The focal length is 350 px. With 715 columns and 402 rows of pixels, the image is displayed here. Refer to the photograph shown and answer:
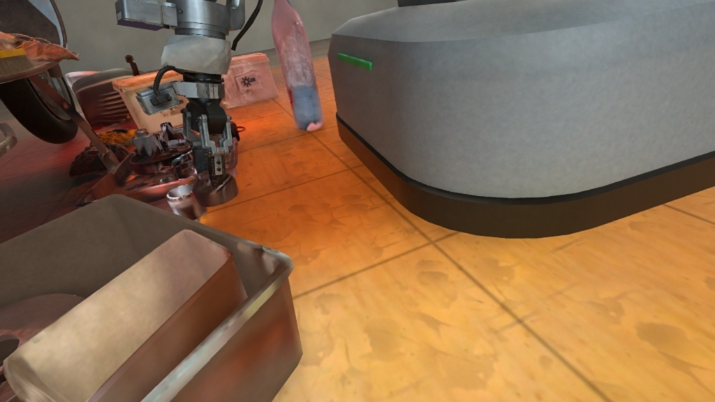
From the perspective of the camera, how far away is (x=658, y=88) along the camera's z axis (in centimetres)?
30.5

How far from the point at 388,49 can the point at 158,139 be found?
707 millimetres

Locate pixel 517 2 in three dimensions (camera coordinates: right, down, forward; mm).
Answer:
(152, -189, 334)

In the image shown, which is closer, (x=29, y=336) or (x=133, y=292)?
(x=133, y=292)

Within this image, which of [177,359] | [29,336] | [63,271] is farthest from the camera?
[63,271]

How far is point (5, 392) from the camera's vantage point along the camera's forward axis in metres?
0.268

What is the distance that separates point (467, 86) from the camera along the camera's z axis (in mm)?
310

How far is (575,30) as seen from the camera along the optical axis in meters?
0.279

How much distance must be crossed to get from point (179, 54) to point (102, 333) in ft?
1.063

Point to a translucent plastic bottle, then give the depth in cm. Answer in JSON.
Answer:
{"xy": [291, 31], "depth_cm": 81.7}

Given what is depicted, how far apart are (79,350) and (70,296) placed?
0.155 m

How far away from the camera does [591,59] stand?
0.923 ft

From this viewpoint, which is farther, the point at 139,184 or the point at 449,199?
the point at 139,184

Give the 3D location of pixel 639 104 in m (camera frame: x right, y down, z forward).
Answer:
(0.246, -0.084, 0.307)

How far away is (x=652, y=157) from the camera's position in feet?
1.124

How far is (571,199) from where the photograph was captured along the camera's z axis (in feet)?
1.099

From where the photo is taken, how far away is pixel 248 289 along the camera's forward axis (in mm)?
331

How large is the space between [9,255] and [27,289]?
4.2 centimetres
